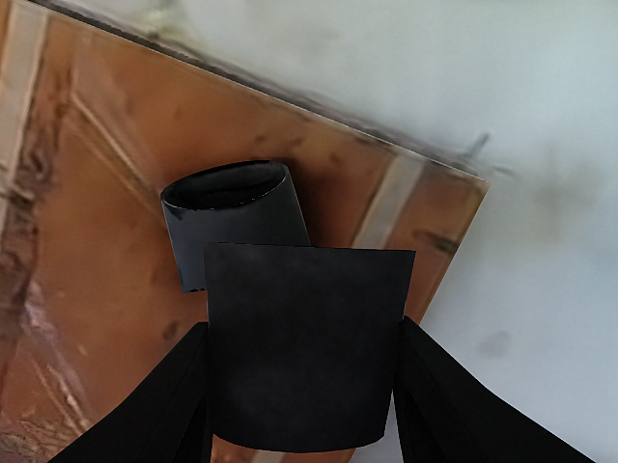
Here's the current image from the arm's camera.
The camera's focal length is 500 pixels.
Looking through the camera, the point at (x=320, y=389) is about 10.0 cm away.
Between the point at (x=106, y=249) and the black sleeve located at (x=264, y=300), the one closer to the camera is the black sleeve located at (x=264, y=300).
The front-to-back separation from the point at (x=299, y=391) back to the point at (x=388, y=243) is 5.6 cm.
